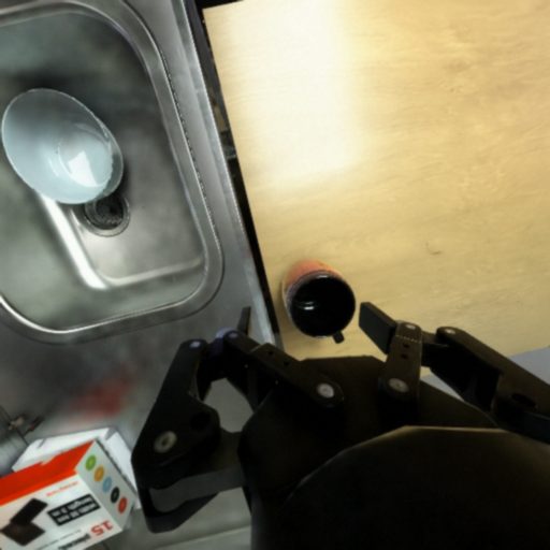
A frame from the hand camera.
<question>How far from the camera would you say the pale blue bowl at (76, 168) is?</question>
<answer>41.0 centimetres</answer>
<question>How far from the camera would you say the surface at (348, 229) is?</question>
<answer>33.8 centimetres</answer>
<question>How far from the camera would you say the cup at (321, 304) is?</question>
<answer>35.3 centimetres</answer>
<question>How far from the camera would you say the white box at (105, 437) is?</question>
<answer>39.8 centimetres</answer>
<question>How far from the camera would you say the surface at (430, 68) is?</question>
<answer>28.8 centimetres</answer>
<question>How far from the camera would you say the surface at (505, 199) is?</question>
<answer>34.4 centimetres</answer>
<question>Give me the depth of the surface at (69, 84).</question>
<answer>35.4 centimetres</answer>
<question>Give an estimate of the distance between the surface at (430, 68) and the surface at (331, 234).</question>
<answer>26.4 centimetres</answer>
